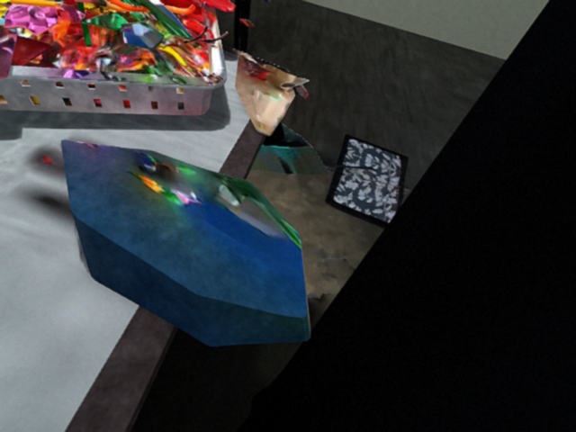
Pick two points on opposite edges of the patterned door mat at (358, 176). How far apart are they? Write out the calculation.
Real size ≈ 32.3 cm
Opposite edges: (334, 168), (402, 193)
Size in the image = √((402 − 334)² + (193 − 168)²) = 72 px
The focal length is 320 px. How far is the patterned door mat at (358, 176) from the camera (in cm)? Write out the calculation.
Distance from the camera = focal length × real size / size in the image = 320 × 32.3 / 72 = 143.6 cm
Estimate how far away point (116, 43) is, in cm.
46.3
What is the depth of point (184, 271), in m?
0.310
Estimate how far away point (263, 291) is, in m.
0.335
